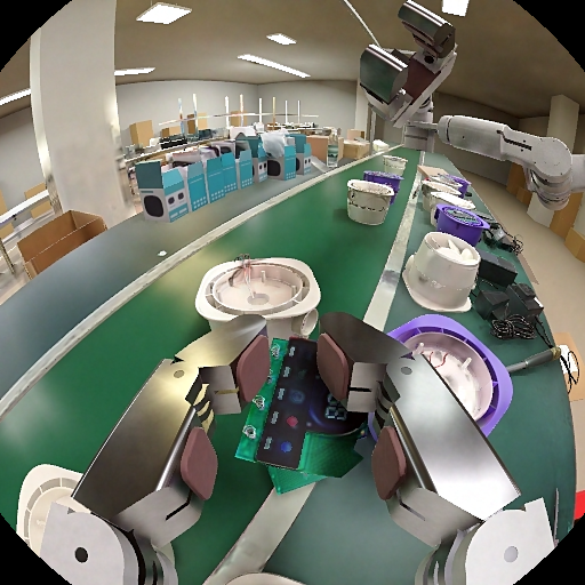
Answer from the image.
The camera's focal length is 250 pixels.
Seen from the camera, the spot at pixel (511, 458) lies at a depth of 183 mm.
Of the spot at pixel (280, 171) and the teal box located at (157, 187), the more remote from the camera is the spot at pixel (280, 171).
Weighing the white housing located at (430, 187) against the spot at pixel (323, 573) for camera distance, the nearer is the spot at pixel (323, 573).
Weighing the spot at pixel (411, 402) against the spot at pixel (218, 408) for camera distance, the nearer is the spot at pixel (411, 402).
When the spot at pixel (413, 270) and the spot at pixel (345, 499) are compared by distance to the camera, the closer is the spot at pixel (345, 499).
